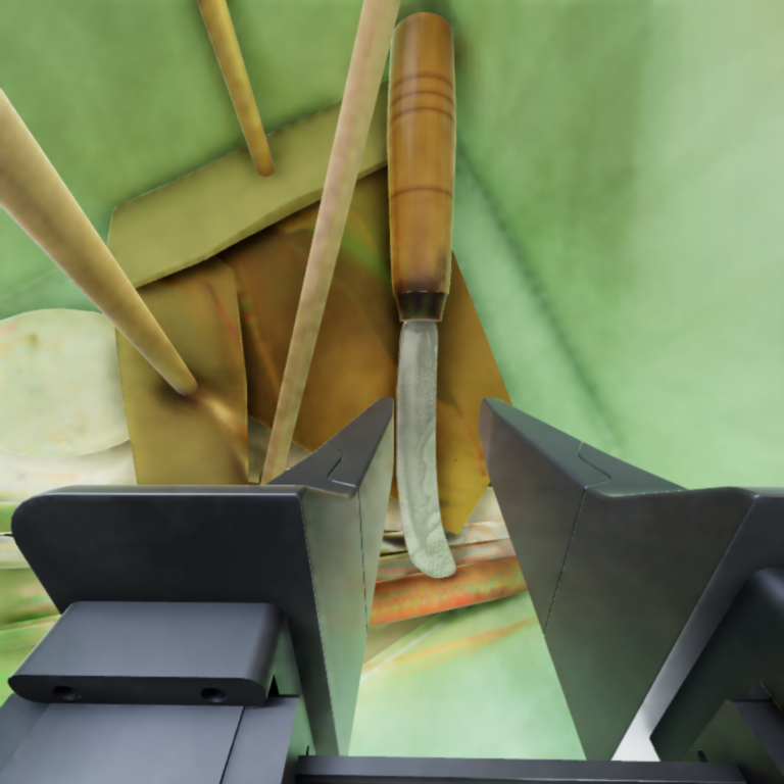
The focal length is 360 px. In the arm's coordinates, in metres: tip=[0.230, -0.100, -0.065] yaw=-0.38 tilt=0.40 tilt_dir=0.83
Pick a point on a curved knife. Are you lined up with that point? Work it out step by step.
Curved knife: pixel (432, 190)
Going straight down, the gripper lands at: (418, 404)
Offset right in the picture: about 0.002 m
Offset up in the picture: about 0.071 m
Picture right, in the arm's axes = (cos(yaw), sin(yaw)) = (cos(-0.38), sin(-0.38)) = (0.929, -0.371)
Picture up, in the arm's axes = (-sin(yaw), cos(yaw)) = (0.371, 0.929)
Move = offset right * picture right + offset up * picture up = 0.002 * (0.929, -0.371) + 0.071 * (0.371, 0.929) = (0.028, 0.065) m
Goal = tip + move = (0.230, -0.100) + (0.028, 0.065) = (0.258, -0.035) m
Distance to move = sqrt(0.028^2 + 0.065^2) = 0.071 m
Lined up (within 0.02 m)? 0.071 >= 0.02, so no
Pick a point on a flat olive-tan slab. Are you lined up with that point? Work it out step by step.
Flat olive-tan slab: pixel (192, 211)
Going straight down, the gripper lands at: (418, 404)
Offset right in the picture: about -0.077 m
Offset up in the picture: about 0.066 m
Picture right, in the arm's axes = (cos(yaw), sin(yaw)) = (cos(-0.38), sin(-0.38)) = (0.929, -0.371)
Picture up, in the arm's axes = (-sin(yaw), cos(yaw)) = (0.371, 0.929)
Move = offset right * picture right + offset up * picture up = -0.077 * (0.929, -0.371) + 0.066 * (0.371, 0.929) = (-0.047, 0.090) m
Goal = tip + move = (0.230, -0.100) + (-0.047, 0.090) = (0.183, -0.010) m
Distance to move = sqrt((-0.047)^2 + 0.090^2) = 0.102 m
Lined up (within 0.02 m)? 0.102 >= 0.02, so no
